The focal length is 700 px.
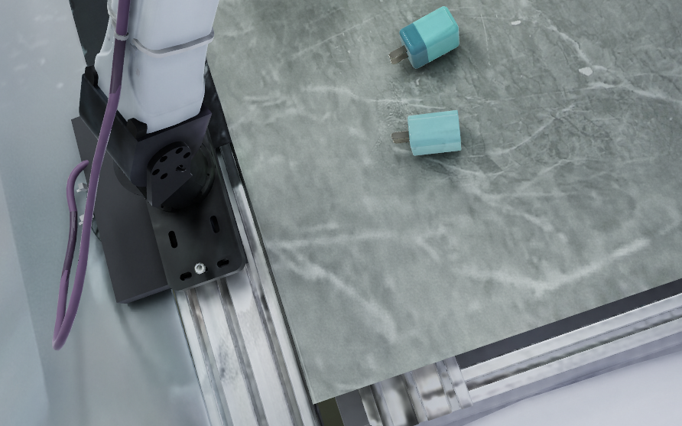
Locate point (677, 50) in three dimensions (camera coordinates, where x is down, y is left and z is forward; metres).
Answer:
(-0.139, -0.288, 0.599)

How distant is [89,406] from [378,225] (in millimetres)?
306

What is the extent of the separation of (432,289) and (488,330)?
0.06 metres

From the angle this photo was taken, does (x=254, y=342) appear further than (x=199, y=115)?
Yes

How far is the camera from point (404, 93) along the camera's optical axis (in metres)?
0.64

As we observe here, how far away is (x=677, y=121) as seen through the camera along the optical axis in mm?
588

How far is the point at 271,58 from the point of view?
26.18 inches

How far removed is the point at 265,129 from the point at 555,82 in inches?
10.35

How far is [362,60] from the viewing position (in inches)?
25.53

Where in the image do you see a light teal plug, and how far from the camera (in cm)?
(434, 128), 58.1 cm

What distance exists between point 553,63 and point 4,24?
1.768 feet

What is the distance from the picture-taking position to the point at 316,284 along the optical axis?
0.62 metres

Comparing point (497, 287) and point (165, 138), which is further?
point (497, 287)

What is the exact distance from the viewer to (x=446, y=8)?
1.964ft

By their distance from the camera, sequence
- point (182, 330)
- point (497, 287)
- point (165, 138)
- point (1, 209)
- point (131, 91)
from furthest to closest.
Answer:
point (1, 209), point (182, 330), point (497, 287), point (165, 138), point (131, 91)

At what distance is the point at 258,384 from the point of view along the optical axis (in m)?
0.61

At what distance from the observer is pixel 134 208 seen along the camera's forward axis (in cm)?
63.9

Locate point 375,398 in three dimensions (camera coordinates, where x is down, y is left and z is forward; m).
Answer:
(0.163, -0.030, 0.615)
